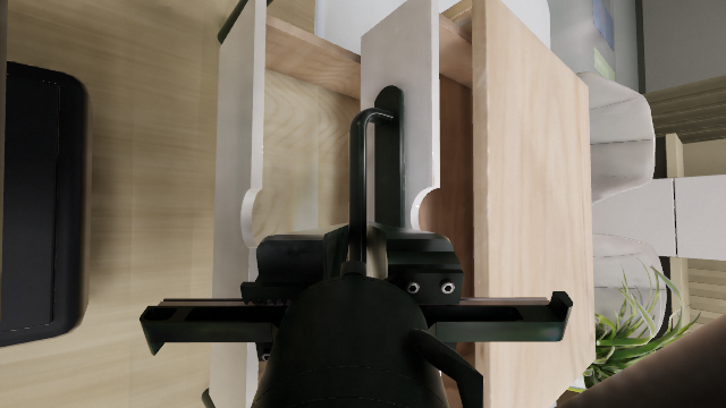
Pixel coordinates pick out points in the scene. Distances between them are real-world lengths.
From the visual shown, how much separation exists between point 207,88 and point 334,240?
1040mm

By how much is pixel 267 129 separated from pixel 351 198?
0.14 metres

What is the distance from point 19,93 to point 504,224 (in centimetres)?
82.3

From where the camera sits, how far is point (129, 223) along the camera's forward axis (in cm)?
83.7

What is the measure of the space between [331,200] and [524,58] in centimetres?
22.8

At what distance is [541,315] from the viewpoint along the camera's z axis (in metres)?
0.12

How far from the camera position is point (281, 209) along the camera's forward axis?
297mm

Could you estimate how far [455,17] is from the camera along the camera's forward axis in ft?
0.78

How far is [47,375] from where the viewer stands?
727 millimetres

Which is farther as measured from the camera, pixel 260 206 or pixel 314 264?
pixel 260 206

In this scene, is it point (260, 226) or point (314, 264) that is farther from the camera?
point (260, 226)

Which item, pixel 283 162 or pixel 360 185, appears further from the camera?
pixel 283 162

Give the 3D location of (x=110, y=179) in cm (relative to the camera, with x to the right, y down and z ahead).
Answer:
(-69.3, -6.7, 81.3)

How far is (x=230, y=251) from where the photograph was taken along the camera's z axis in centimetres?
23.0

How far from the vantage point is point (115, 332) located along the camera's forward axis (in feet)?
2.66

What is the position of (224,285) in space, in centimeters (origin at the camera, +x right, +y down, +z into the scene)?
(-11.3, 6.6, 24.2)

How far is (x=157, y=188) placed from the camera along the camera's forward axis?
0.88 meters

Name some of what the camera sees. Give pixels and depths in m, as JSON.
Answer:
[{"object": "green spider plant", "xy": [617, 341], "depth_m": 0.550}]
